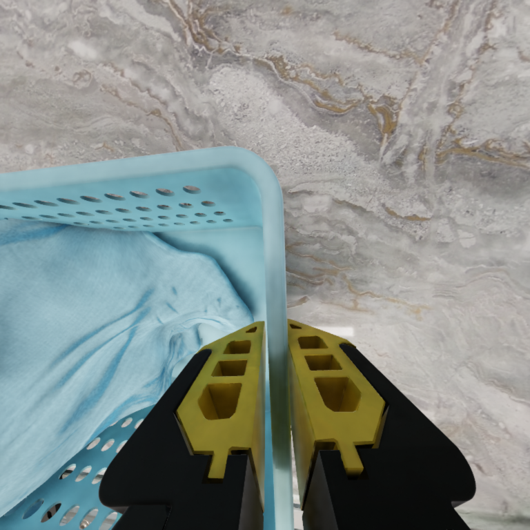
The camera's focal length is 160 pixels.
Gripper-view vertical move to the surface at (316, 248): up
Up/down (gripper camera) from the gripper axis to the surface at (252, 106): up
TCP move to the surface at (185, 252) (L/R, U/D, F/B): left: 7 cm, up: 2 cm, forward: 6 cm
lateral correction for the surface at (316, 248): right
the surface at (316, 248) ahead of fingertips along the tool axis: 7 cm
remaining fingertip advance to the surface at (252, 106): 12 cm
